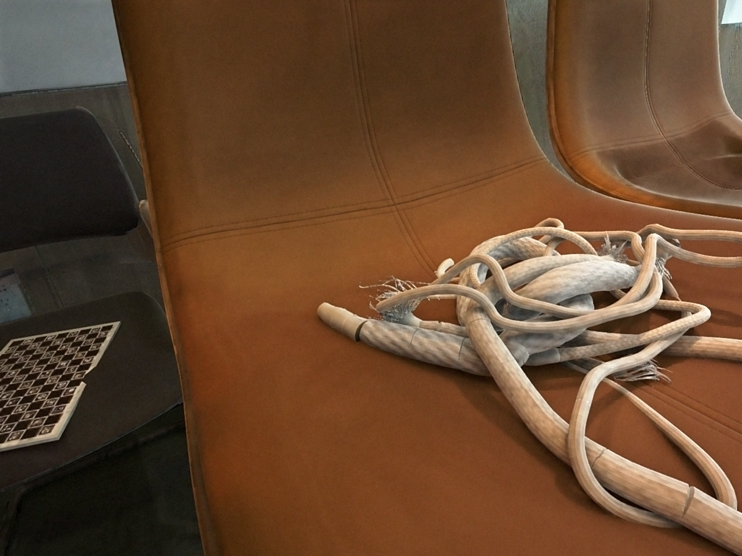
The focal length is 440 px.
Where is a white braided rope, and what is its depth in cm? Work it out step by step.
Pixel: (614, 468)
Edge pixels: (654, 512), (672, 477)
Apparent size = √((672 − 654)² + (512 − 477)²) = 39 px
Actual size ≈ 1.4 cm
Distance = focal length × actual size ÷ apparent size = 440 × 1.4 ÷ 39 = 15.8 cm
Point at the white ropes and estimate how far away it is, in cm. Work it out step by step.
Pixel: (365, 332)
Edge pixels: (401, 355), (408, 326)
Apparent size = √((408 − 401)² + (355 − 326)²) = 30 px
Actual size ≈ 1.8 cm
Distance = focal length × actual size ÷ apparent size = 440 × 1.8 ÷ 30 = 26.4 cm
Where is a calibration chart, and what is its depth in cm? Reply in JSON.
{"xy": [42, 391], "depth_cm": 67.7}
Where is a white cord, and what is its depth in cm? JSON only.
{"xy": [585, 353], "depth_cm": 24.1}
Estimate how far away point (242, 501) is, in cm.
15.5
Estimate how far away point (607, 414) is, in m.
0.21
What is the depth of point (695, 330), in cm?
26.5
